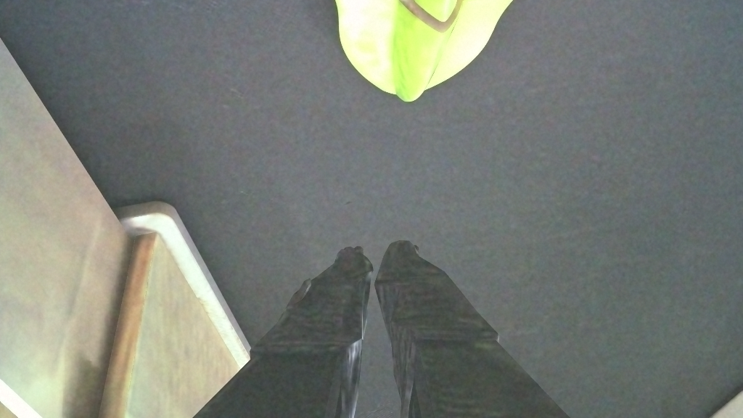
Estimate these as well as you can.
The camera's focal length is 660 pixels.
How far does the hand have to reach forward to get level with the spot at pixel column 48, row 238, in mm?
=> 60 mm
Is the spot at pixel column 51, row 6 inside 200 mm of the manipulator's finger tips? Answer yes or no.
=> yes
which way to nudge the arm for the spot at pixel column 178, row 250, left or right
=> left
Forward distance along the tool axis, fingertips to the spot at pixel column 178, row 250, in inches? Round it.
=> 4 in
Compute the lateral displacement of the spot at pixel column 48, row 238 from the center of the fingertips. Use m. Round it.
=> 0.10 m to the left
